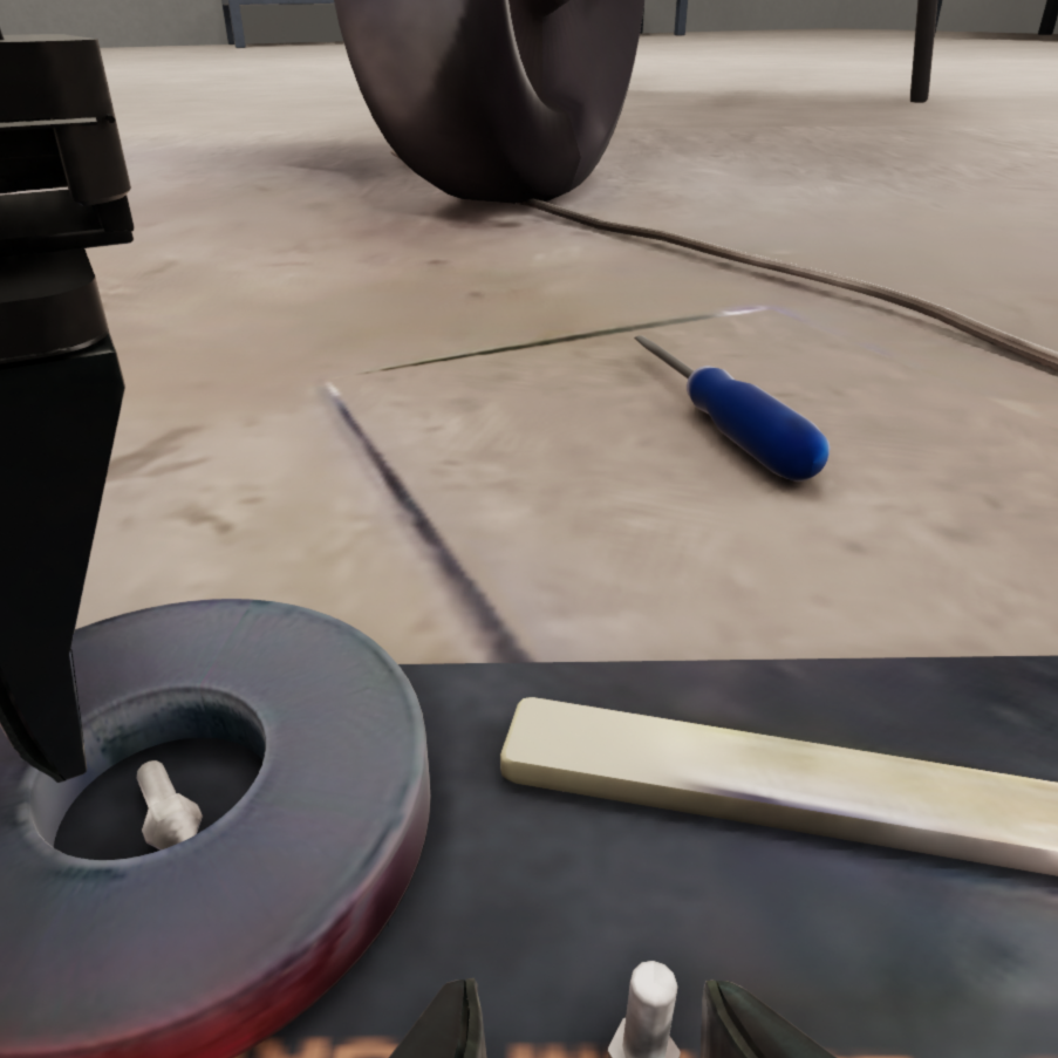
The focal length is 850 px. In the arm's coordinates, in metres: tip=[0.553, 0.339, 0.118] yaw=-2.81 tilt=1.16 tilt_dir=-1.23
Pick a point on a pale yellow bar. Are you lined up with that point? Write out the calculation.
Pale yellow bar: at (907, 817)
Where the gripper would land, going straight down: below the image
Gap right in the image ≈ 0.062 m
Gap up in the image ≈ 0.053 m
Image right, in the arm's axes = (cos(yaw), sin(yaw)) = (cos(-2.81), sin(-2.81)) = (-0.946, -0.326)
Image up, in the arm's axes = (-sin(yaw), cos(yaw)) = (0.326, -0.946)
Move = gap right × image right + gap up × image up = 0.062 × (-0.946, -0.326) + 0.053 × (0.326, -0.946) = (-0.041, -0.070) m
Goal = tip + move = (0.553, 0.339) + (-0.041, -0.070) = (0.512, 0.269) m
Length of the move = √((-0.041)² + (-0.070)²) = 0.081 m
Lined up (within 0.02 m)? 0.081 ≥ 0.02, so no
